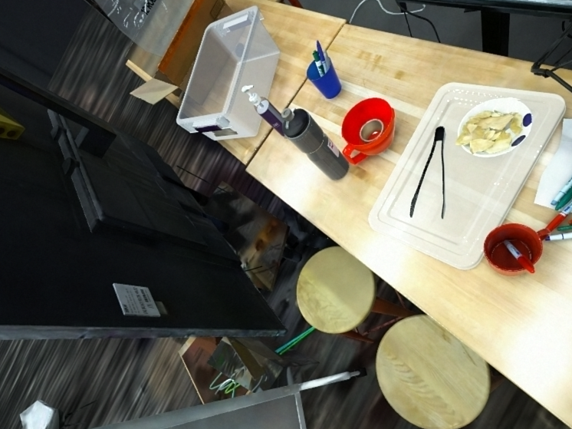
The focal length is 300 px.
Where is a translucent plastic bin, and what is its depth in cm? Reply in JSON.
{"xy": [228, 53], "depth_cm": 122.1}
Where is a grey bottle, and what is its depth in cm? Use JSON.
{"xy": [317, 141], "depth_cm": 70.7}
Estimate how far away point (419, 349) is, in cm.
94.4
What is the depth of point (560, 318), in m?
0.55
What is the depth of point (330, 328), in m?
1.11
